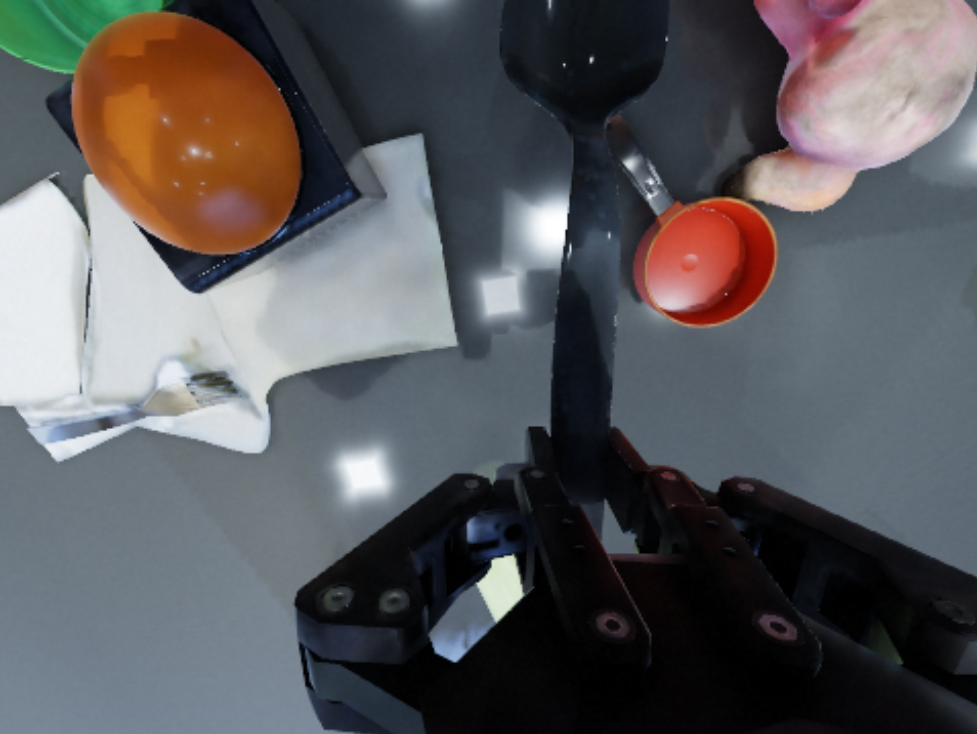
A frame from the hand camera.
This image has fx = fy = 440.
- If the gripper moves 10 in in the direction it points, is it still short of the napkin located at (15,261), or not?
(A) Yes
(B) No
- (B)
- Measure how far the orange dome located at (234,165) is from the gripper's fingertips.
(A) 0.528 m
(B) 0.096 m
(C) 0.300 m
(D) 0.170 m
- (D)
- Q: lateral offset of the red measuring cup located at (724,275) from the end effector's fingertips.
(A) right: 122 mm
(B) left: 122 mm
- (A)
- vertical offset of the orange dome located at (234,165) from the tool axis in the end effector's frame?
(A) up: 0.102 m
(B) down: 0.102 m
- (A)
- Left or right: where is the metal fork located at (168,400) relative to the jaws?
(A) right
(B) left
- (B)
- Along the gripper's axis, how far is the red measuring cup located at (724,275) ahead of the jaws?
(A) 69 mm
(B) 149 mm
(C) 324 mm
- (B)
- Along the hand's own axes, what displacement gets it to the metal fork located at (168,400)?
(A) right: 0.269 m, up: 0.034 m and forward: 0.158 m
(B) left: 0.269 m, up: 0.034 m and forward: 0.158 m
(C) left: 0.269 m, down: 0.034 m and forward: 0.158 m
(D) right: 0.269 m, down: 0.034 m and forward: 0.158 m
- (C)
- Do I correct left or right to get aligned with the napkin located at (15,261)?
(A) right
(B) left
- (B)
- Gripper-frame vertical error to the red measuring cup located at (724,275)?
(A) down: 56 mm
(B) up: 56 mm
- (B)
